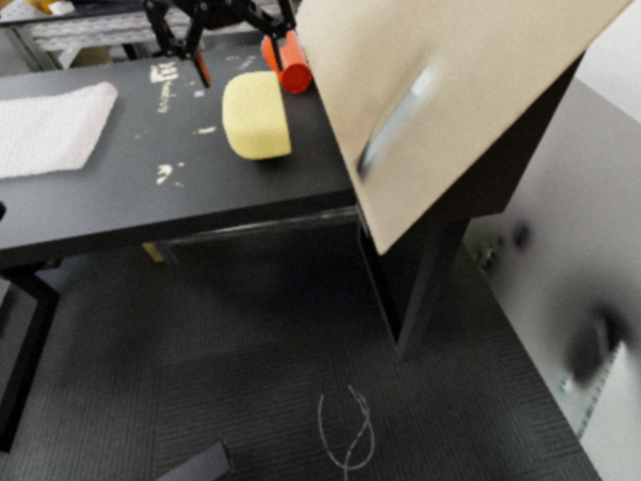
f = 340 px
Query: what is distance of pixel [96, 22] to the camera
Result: approx. 0.713 metres
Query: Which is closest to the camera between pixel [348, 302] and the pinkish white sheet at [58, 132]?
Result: the pinkish white sheet at [58, 132]
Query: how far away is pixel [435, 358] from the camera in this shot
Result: approx. 1.040 metres
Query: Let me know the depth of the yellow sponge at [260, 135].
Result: approx. 0.422 metres
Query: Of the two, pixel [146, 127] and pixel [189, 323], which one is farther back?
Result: pixel [189, 323]
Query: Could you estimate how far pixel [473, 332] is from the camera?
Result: approx. 1.084 metres
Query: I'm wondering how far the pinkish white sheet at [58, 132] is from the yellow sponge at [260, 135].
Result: approx. 0.350 metres
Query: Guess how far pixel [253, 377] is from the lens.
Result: approx. 1.043 metres
